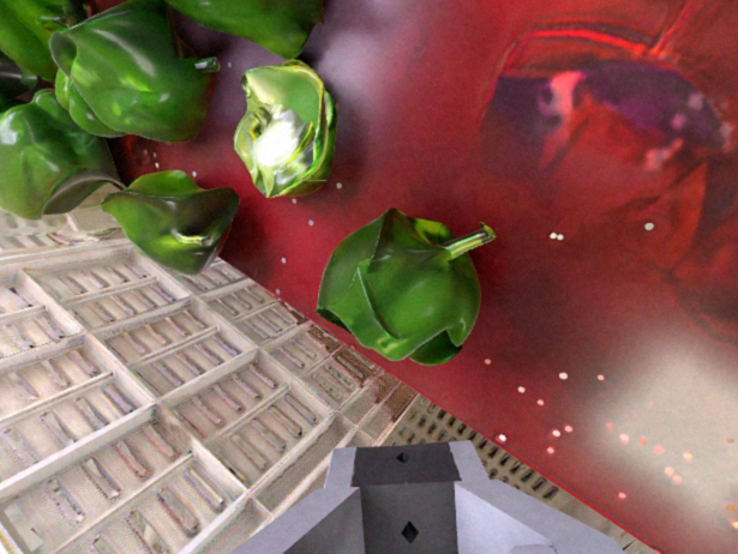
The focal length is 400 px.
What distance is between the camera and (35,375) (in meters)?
0.230

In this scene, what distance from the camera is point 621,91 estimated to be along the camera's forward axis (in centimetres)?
17.7

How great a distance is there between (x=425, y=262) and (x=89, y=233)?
38.9cm

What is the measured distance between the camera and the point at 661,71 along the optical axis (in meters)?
0.168

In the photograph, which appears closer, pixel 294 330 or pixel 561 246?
pixel 561 246

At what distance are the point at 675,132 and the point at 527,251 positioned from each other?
0.257 feet

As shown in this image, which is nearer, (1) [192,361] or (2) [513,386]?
(2) [513,386]

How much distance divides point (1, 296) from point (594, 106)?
369 mm

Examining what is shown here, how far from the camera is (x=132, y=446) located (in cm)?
21.7

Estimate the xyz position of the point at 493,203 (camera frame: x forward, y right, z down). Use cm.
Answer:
(21.4, 6.6, -3.9)

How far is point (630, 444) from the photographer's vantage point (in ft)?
0.700

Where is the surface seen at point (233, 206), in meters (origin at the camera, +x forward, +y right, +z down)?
(0.288, -0.097, -0.050)

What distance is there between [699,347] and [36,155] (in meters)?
0.440

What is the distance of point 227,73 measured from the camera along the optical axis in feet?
0.899

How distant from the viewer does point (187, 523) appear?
32.1 centimetres

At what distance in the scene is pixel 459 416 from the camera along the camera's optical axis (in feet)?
0.849

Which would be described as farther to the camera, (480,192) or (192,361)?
(192,361)

